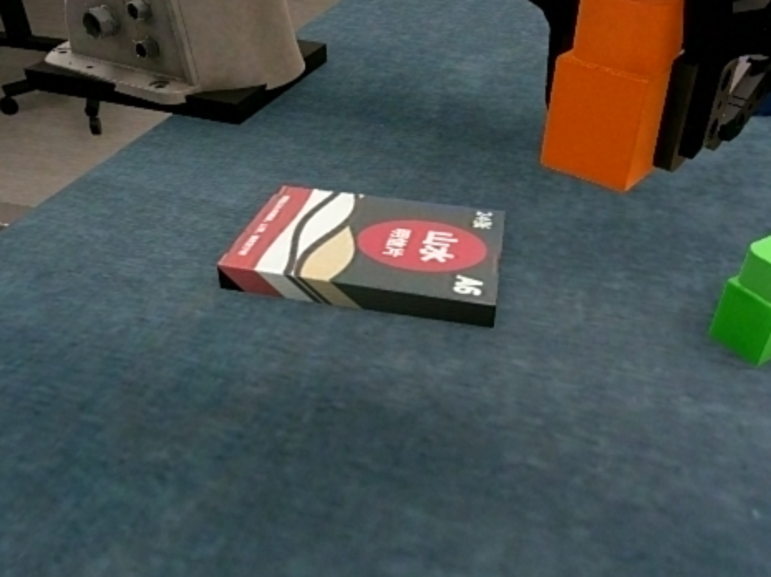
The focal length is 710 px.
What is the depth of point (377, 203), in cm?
45.3
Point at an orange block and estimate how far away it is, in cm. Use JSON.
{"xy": [640, 14], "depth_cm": 19.8}
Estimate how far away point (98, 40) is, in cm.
60.2
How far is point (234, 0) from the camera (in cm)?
56.1
